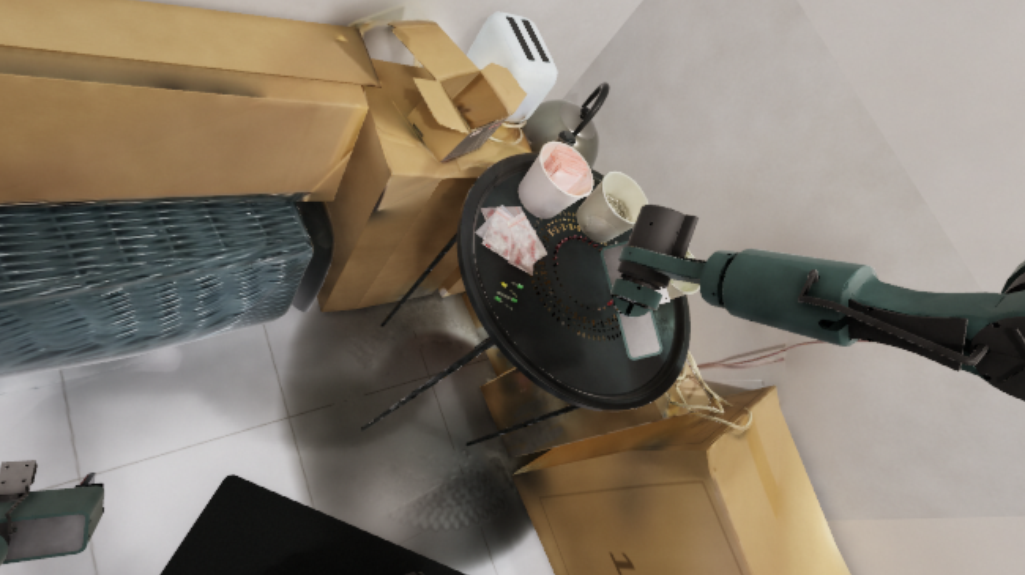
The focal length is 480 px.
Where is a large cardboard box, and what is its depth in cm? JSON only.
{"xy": [232, 104], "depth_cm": 70.6}
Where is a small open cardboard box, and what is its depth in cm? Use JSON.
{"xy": [454, 100], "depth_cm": 96.0}
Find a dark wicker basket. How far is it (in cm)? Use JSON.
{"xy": [32, 296], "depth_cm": 71.8}
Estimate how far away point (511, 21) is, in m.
0.947
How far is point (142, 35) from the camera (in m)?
0.651
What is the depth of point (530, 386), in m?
1.324
